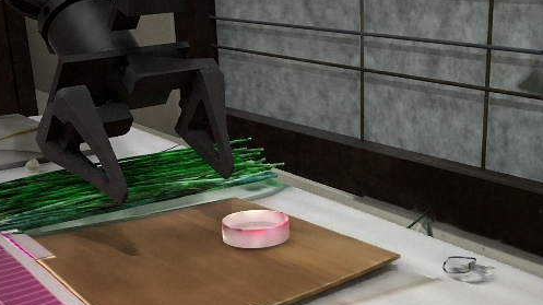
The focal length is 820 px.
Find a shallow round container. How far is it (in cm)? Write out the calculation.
Pixel: (234, 232)
Edge pixels: (222, 229), (289, 229)
Size in the image = 289 - 222 = 67 px
True size: about 5.2 cm
Distance from the camera = focal length * true size / size in the image = 820 * 5.2 / 67 = 63.6 cm
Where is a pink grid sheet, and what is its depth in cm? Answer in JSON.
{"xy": [15, 234], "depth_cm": 65.7}
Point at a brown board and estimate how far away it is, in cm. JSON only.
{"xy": [164, 274], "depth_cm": 57.4}
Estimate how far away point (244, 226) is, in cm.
65.2
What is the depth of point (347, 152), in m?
1.592
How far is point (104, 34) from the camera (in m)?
0.588
